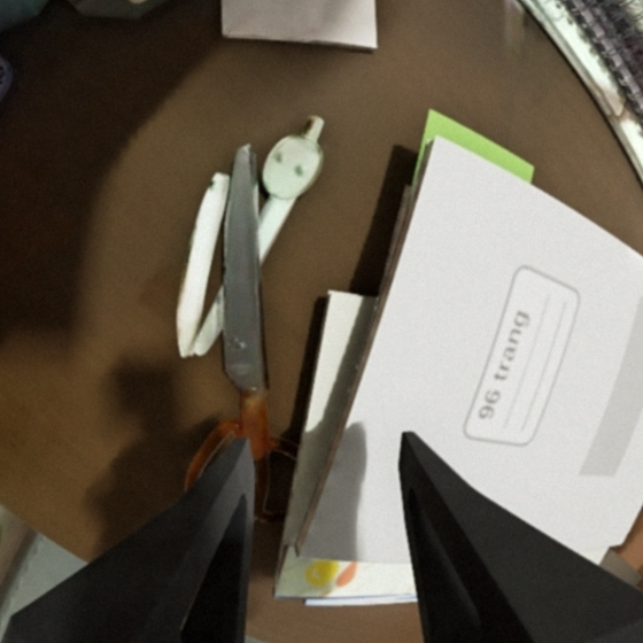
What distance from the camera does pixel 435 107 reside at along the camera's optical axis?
15.1 cm

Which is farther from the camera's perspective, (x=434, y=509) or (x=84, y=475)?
(x=84, y=475)

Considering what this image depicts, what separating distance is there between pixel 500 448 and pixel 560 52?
18.6 centimetres

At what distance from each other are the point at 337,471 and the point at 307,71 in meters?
0.146

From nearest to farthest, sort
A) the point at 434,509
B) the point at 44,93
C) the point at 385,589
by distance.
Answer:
the point at 434,509
the point at 44,93
the point at 385,589

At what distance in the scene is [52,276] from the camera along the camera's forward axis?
145 millimetres

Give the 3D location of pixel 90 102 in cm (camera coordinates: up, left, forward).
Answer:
(8.3, 9.0, 12.9)

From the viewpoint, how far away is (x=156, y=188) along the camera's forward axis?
0.471ft

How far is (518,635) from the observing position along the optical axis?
3.7 centimetres

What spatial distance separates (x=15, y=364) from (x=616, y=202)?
0.302 metres

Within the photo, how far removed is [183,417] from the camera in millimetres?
170

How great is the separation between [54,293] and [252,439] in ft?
0.335

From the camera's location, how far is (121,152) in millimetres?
137

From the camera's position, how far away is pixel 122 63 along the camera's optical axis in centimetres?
12.7

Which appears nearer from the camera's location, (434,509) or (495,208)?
(434,509)

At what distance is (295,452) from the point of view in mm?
175

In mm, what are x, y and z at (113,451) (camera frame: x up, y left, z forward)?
(-60, 95, 169)
